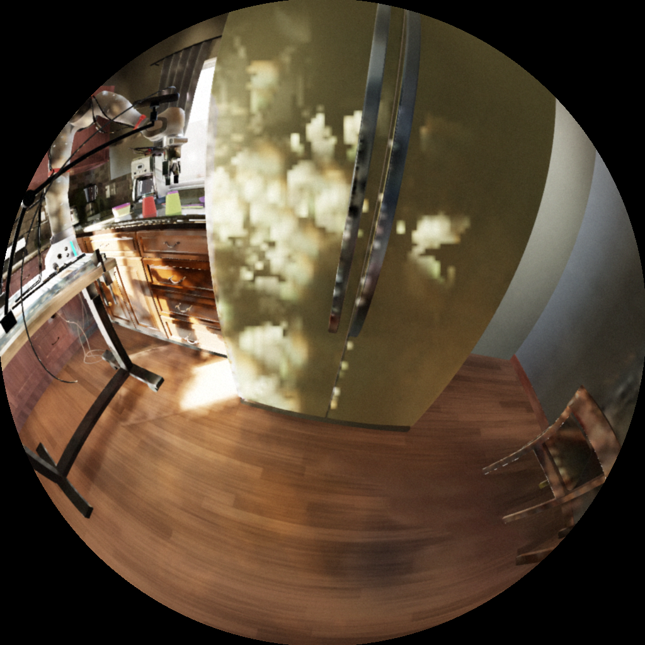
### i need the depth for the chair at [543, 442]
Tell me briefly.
Its depth is about 549 mm.

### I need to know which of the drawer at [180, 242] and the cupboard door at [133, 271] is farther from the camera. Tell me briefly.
It would be the cupboard door.

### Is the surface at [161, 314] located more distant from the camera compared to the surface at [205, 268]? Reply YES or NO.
YES

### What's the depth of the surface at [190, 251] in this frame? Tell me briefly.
Its depth is about 788 mm.

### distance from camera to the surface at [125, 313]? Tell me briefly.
Its depth is about 1132 mm.

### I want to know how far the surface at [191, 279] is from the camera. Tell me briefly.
879 mm from the camera.

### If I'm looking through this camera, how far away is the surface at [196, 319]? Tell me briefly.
About 1032 mm from the camera.

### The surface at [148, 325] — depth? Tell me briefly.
Roughly 1161 mm from the viewpoint.

